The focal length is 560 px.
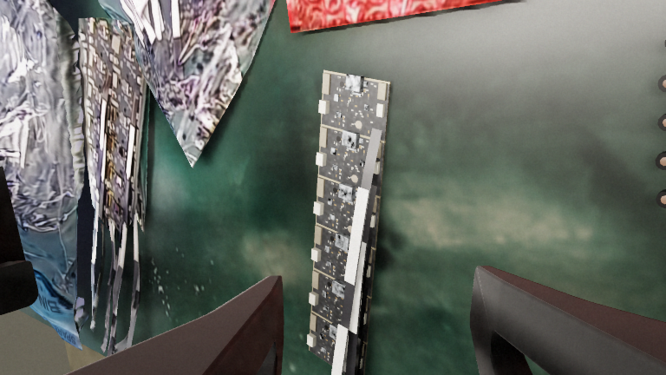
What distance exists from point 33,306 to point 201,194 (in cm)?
26.1

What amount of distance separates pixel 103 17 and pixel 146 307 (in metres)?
0.198

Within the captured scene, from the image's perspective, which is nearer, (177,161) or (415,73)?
(415,73)

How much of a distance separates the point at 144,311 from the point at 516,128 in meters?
0.318

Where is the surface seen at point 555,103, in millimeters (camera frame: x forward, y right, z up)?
(167, 66, 25)

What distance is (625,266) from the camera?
0.161 metres

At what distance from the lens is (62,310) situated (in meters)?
0.459

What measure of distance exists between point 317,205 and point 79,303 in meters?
0.300

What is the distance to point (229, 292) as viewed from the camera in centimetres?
31.7

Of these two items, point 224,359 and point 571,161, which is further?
point 571,161

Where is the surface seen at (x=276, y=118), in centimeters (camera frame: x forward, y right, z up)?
(25.9, -2.6, 3.2)

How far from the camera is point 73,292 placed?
44.6cm

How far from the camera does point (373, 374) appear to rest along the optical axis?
9.66 inches

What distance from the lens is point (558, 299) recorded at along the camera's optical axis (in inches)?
3.15

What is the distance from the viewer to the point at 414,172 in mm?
209

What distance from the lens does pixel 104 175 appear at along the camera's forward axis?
0.392 metres

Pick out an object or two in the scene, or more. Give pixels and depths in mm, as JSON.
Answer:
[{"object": "black circuit board strip", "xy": [362, 167], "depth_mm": 225}]

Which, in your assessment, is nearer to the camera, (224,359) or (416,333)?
(224,359)
